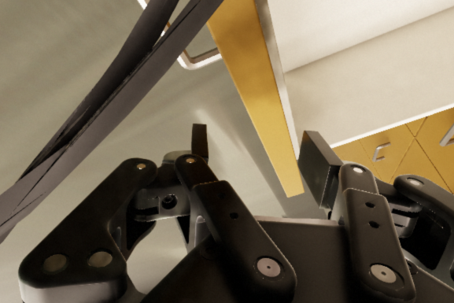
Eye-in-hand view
Should you shift left or right to be lined up with the spot at pixel [297, 152]? Answer: Right
Give me the in-plane correction for aiming the gripper at the spot at pixel [378, 13]. A rough figure will do. Say it as you would aloud. Answer: Right six inches, then up two inches
What vertical correction in the tool frame aligns the tool tip with the spot at pixel [297, 152]? A rough figure will do. Say it as you would aloud. Answer: Down three inches
Robot self-check: advance 11 inches in gripper direction; still short of the spot at pixel [297, 152]? Answer: Nope
Would the spot at pixel [378, 13] remain out ahead of the end effector after it moves 5.4 inches forward? Answer: Yep
